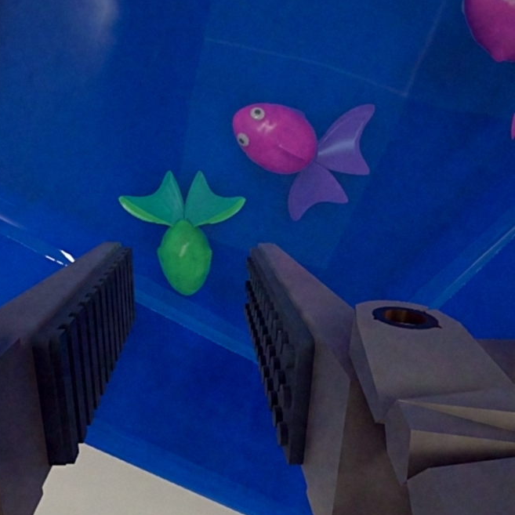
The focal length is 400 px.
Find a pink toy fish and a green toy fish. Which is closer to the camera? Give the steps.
Pink toy fish: pixel (258, 129), depth ≈ 10.3 cm
Green toy fish: pixel (175, 253), depth ≈ 12.4 cm
Comparison: 10.3 < 12.4
Answer: pink toy fish
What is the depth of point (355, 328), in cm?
3.9
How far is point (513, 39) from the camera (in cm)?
8.8
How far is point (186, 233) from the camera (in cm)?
12.4
